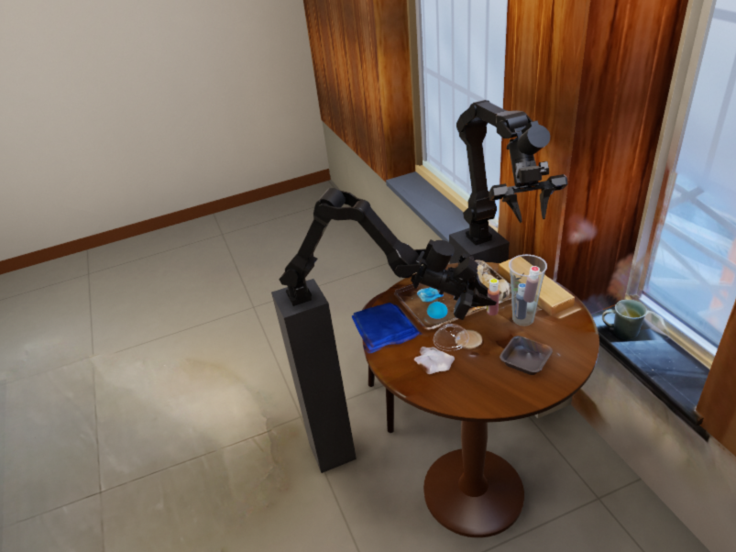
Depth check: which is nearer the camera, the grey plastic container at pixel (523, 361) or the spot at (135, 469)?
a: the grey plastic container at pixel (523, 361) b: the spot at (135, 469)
a: the grey plastic container at pixel (523, 361)
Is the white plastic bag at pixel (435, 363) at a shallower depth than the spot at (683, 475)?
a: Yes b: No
a: Yes
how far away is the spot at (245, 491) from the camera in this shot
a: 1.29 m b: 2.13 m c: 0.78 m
b: 2.13 m
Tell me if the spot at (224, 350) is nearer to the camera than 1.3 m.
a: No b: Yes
a: No
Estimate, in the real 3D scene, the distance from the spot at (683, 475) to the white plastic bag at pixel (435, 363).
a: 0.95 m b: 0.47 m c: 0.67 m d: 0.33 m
a: 0.95 m
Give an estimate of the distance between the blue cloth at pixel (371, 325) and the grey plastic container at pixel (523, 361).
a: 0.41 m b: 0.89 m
a: 0.41 m
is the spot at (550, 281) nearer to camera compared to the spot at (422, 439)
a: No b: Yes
b: Yes
